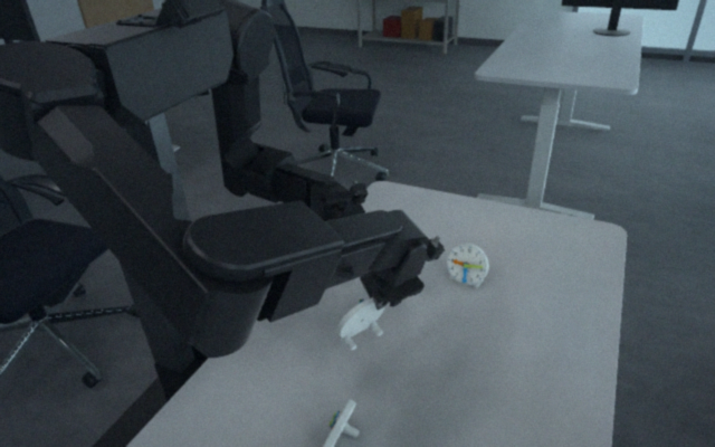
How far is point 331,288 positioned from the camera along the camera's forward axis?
1146 mm

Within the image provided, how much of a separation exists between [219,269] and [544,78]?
2.225m

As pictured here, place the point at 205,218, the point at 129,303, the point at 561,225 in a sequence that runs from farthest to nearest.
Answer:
the point at 129,303 > the point at 561,225 > the point at 205,218

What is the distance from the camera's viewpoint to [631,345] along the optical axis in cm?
195.7

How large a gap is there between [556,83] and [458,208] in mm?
1201

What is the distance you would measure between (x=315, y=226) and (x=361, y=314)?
33.2 centimetres

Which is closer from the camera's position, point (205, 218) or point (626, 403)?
point (205, 218)

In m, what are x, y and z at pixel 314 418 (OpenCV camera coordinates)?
(-0.072, 0.326, 0.864)

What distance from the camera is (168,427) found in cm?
86.0

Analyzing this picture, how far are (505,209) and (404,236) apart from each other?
0.781m

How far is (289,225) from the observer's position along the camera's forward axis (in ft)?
1.768

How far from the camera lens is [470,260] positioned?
1122 millimetres

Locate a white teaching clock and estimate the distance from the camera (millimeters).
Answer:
(465, 265), 1120 millimeters

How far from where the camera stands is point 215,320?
465 millimetres

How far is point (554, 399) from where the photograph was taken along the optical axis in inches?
34.56

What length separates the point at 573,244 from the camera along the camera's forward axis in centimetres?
125.4

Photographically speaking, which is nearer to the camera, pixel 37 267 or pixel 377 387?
pixel 377 387

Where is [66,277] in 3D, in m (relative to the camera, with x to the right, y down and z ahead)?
(-0.981, 0.183, 1.744)
